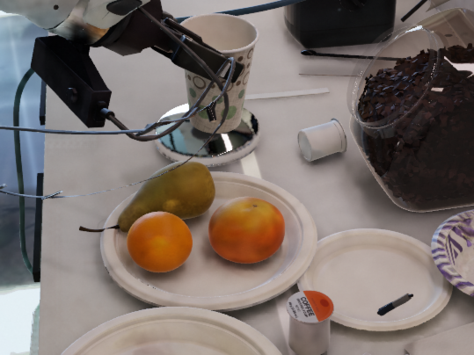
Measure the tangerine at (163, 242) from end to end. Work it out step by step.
Real span ≈ 6.5 cm
Endpoints: (126, 242), (192, 242)
Span in pixels = 192 - 126 = 66 px
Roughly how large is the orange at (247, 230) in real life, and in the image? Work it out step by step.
Real span ≈ 7.7 cm
Endpoints: (208, 230), (284, 230)
Span in pixels = 284 - 208 = 76 px
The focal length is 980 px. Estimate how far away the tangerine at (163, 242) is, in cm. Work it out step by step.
Depth = focal length × real span / span in pixels = 980 × 6.5 / 66 = 96.5 cm
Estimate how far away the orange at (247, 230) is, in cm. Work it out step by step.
Depth = focal length × real span / span in pixels = 980 × 7.7 / 76 = 99.3 cm
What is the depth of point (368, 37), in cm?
137.2
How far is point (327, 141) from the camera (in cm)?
113.0
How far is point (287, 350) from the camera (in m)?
0.90
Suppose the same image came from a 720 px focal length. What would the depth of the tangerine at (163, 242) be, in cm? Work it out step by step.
Depth = focal length × real span / span in pixels = 720 × 6.5 / 66 = 70.9 cm
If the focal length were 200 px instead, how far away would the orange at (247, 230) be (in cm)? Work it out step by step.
Depth = focal length × real span / span in pixels = 200 × 7.7 / 76 = 20.3 cm
